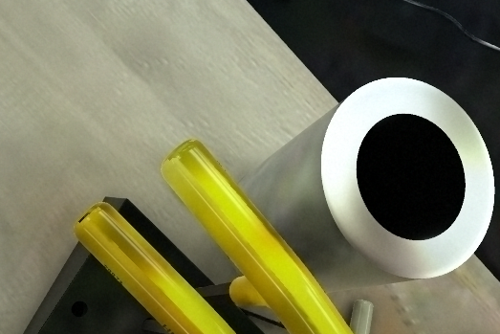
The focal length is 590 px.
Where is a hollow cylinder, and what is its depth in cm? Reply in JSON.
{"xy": [413, 210], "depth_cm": 33.7}
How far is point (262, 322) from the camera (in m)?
0.421
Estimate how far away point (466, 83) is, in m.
1.620
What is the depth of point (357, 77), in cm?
151.3
